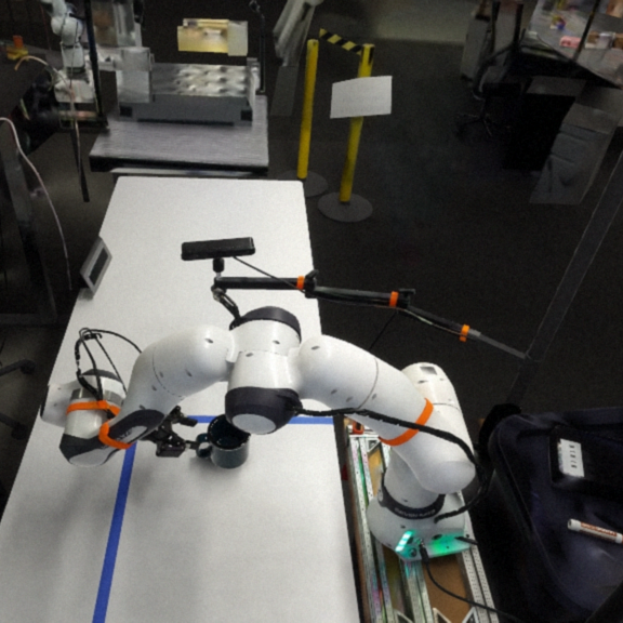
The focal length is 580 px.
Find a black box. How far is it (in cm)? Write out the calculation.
Pixel: (592, 464)
Edge pixels: (587, 495), (601, 435)
Span in pixels = √((601 - 587)² + (495 - 435)²) = 62 px
Physical span ≈ 12.5 cm
Distance from the camera = focal length × physical span / span in pixels = 580 × 12.5 / 62 = 116.9 cm
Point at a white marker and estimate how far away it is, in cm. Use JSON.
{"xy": [608, 534], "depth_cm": 107.1}
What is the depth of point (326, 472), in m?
1.409
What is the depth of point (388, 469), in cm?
113.2
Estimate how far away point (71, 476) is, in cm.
136.1
